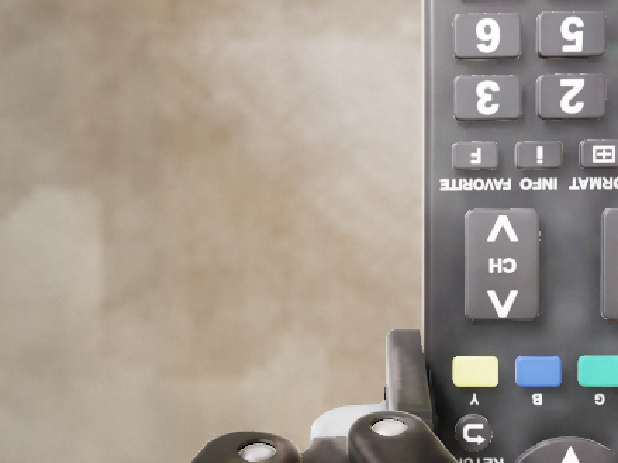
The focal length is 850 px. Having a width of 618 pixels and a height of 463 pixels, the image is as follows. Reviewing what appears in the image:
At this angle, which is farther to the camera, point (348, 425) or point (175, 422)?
point (175, 422)

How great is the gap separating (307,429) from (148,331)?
0.062 meters

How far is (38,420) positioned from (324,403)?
96 millimetres

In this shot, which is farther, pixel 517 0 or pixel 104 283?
pixel 104 283

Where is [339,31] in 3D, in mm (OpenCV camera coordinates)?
(10, -66, 283)

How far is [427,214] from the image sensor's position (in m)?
0.146

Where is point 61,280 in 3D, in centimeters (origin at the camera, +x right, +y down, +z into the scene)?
(-8.2, 1.7, 28.8)

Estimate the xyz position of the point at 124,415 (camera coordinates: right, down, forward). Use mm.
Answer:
(-62, 62, 286)

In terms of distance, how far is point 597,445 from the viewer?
5.56 inches

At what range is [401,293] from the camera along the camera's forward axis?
0.280m

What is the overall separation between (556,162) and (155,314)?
17.6cm

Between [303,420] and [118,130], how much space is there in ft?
0.375

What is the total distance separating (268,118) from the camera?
284 millimetres

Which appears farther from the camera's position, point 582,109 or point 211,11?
point 211,11

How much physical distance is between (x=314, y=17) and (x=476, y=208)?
15.6cm

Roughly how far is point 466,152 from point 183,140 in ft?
0.522

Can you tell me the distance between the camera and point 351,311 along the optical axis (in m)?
0.281

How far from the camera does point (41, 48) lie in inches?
11.42

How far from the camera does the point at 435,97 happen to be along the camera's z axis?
5.71 inches

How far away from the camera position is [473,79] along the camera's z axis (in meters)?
0.143

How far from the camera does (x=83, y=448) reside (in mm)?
287
